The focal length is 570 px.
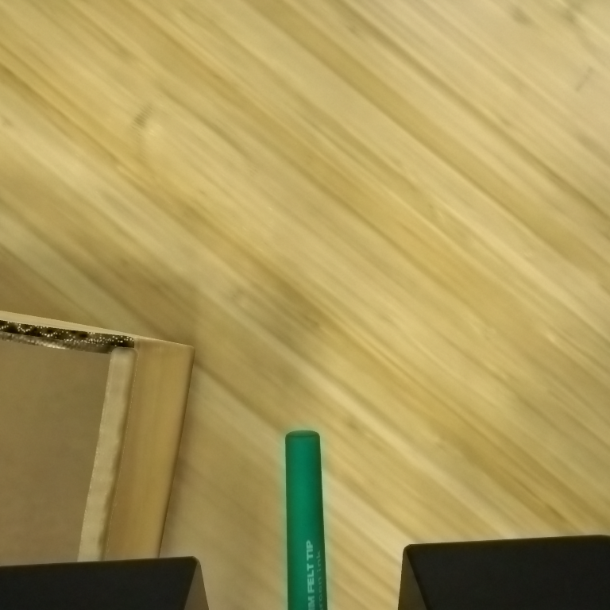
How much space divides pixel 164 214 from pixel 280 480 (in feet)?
0.451

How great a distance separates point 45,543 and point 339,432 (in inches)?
5.46

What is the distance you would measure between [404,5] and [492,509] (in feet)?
0.838

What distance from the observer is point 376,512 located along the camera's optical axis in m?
0.271

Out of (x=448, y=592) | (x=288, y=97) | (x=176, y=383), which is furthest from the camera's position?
(x=288, y=97)

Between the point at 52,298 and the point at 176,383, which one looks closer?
the point at 176,383

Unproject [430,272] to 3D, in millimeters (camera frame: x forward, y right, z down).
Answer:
(283, 62, -16)

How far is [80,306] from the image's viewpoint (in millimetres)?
268

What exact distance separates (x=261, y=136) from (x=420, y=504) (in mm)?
194

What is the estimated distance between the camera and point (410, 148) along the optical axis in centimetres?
28.8

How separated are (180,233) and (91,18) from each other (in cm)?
11.5

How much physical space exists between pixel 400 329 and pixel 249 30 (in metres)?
0.166

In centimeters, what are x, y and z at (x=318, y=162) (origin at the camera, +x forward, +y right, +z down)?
(28.3, 0.6, -7.0)

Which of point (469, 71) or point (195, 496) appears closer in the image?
point (195, 496)

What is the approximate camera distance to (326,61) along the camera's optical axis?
11.35 inches

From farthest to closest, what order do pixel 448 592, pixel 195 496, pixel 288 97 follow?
pixel 288 97 > pixel 195 496 > pixel 448 592

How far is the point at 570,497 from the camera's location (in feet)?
0.914

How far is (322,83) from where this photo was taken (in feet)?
0.942

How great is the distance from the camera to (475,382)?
11.02 inches

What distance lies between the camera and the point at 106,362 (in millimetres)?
260

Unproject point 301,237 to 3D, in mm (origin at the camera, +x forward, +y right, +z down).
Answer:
(279, -2, -33)

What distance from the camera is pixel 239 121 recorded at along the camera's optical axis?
0.282 m
